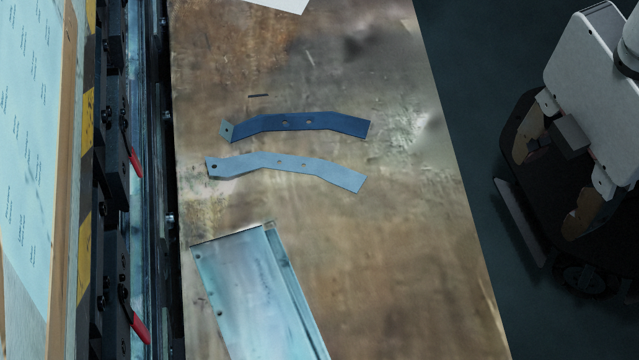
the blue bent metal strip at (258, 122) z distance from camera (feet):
4.4
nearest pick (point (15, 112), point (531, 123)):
point (15, 112)
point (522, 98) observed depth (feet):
6.8
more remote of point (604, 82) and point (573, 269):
point (573, 269)
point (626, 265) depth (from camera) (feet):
5.9
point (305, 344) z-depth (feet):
3.7
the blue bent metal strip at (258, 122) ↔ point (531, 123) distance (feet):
1.5
